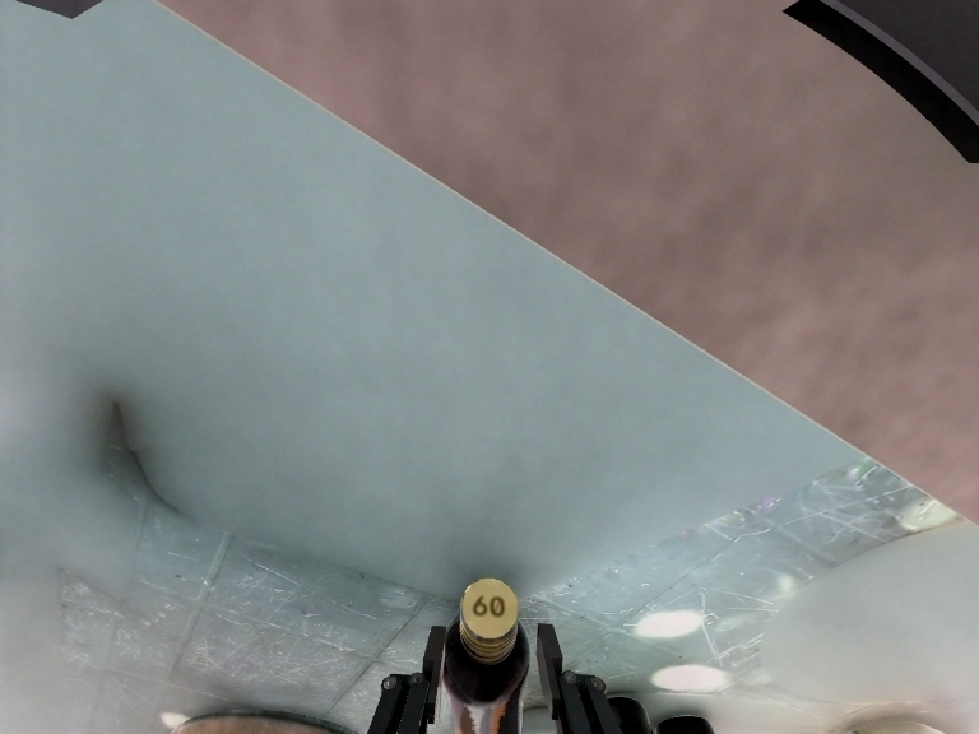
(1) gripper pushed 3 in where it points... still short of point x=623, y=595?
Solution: no
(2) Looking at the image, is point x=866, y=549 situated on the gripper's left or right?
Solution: right
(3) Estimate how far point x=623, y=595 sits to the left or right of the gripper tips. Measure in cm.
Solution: right 7.6 cm
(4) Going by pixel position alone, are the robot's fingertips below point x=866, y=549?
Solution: yes
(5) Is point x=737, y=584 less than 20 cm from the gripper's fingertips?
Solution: yes
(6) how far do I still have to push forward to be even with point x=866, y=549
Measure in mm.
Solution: 16 mm
